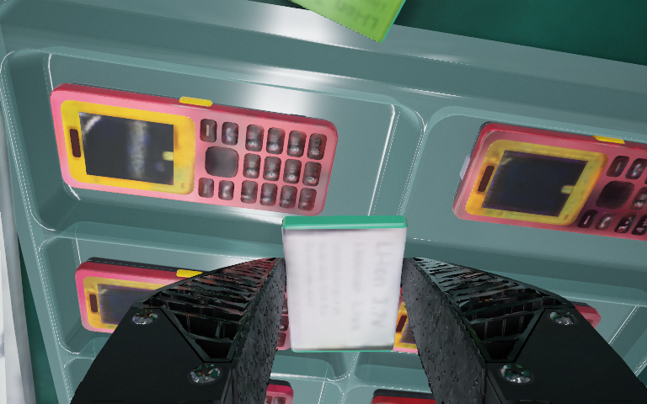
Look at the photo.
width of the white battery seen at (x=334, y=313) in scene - 35 mm.
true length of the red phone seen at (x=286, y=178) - 119 mm.
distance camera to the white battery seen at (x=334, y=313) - 163 mm.
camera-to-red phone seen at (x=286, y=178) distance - 234 mm.
